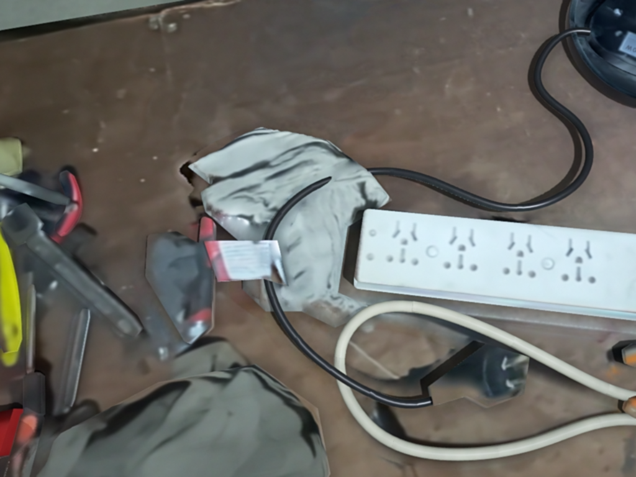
the orange grey screwdriver near column 25, row 430 depth value = 47.2 centimetres
sensor-to-red handled pliers near column 70, row 215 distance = 52.2 centimetres
spatial distance the white power strip near column 535, row 282 to the orange grey screwdriver near column 25, row 430 = 39.9 centimetres
Euclidean distance the black power cord near column 496, row 371 to the red handled pliers near column 70, row 215 = 36.2 centimetres
